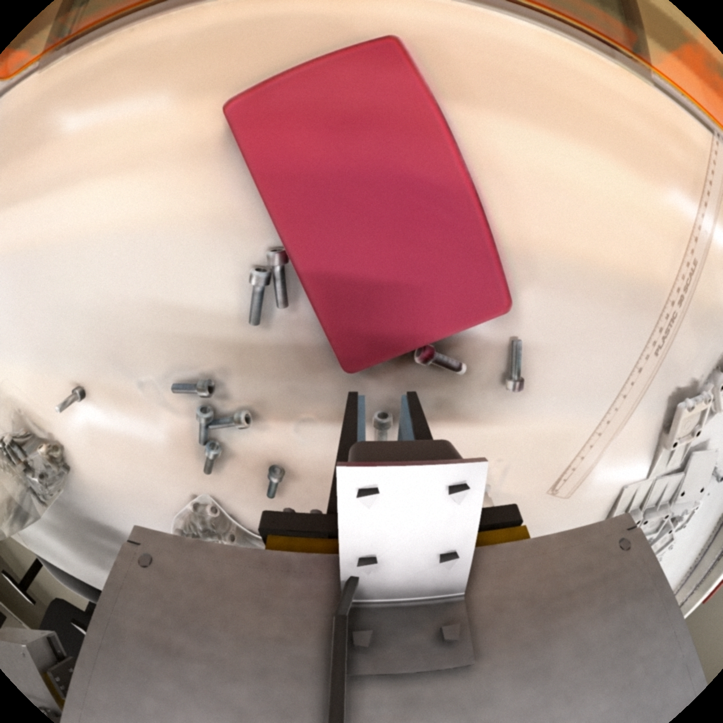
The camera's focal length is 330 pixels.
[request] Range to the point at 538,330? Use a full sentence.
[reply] The point at 538,330 appears at a camera distance of 5.9 inches.
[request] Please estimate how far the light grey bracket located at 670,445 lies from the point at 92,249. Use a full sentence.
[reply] Measured in 3D, the distance from the light grey bracket located at 670,445 to the point at 92,249 is 16.2 inches.
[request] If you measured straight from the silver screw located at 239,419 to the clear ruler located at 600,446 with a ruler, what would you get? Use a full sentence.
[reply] The straight-line distance between the silver screw located at 239,419 and the clear ruler located at 600,446 is 9.0 inches.
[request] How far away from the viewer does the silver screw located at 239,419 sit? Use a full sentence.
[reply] Measured from the camera, the silver screw located at 239,419 is 6.2 inches away.
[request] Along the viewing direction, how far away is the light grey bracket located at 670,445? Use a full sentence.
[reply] Measured from the camera, the light grey bracket located at 670,445 is 6.6 inches away.
